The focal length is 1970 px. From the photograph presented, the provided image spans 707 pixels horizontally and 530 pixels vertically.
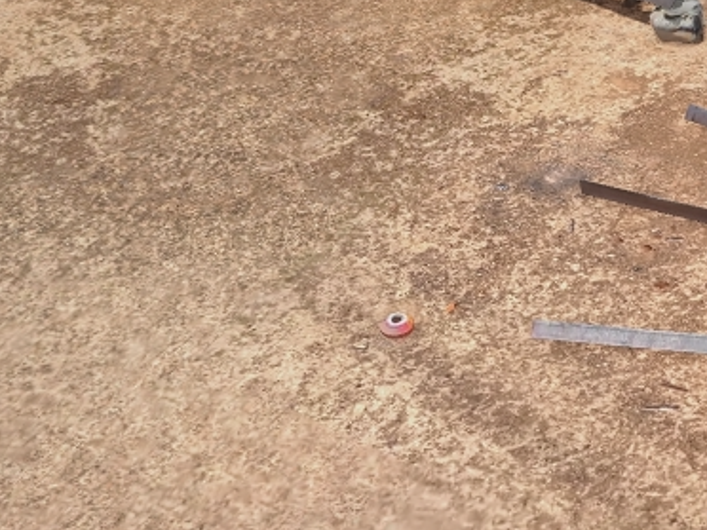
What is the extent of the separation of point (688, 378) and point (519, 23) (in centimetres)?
93.2

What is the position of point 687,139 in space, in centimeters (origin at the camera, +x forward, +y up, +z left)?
(282.0, 18.2, -48.1)

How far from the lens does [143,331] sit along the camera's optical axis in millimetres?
2698

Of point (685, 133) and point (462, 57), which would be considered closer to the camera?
point (685, 133)

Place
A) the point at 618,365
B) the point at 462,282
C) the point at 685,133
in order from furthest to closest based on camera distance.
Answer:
the point at 685,133
the point at 462,282
the point at 618,365

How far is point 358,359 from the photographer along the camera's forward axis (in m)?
2.56

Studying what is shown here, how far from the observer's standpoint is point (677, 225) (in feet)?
8.74

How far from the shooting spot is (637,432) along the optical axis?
235.2 cm

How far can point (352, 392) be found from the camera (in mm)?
2513

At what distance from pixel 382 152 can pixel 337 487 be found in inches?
28.09

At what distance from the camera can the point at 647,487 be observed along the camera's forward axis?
7.462 feet

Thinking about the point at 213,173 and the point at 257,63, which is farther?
the point at 257,63

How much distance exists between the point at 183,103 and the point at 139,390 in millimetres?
698

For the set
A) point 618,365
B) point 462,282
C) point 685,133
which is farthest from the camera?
point 685,133

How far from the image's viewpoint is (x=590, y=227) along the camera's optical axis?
8.849 feet

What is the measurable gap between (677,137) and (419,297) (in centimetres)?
48.1

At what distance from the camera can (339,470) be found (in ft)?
7.88

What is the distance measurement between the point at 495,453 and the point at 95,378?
1.904 ft

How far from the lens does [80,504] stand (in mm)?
2441

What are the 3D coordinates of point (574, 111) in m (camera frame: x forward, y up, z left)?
(2.933, 0.231, -0.331)

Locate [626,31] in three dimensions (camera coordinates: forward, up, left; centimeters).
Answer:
(308.6, 36.9, -42.9)

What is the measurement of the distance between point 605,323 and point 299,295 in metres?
0.43
